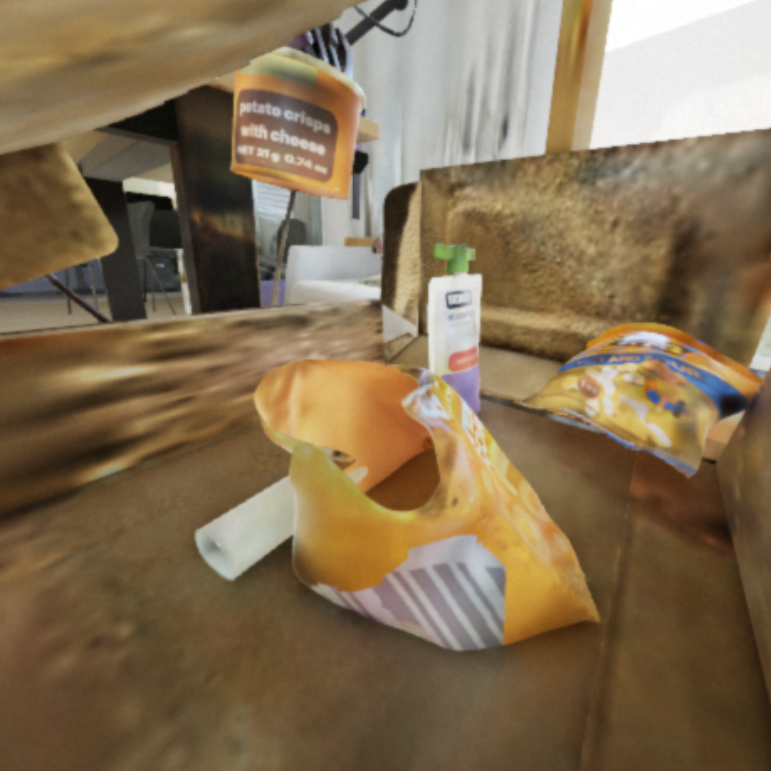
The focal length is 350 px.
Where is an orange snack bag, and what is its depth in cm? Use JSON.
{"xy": [529, 585], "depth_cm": 11.2}
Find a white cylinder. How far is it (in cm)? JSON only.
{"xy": [257, 531], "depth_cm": 13.6}
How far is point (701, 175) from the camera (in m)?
0.245
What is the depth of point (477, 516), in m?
0.111
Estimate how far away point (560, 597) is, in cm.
11.6
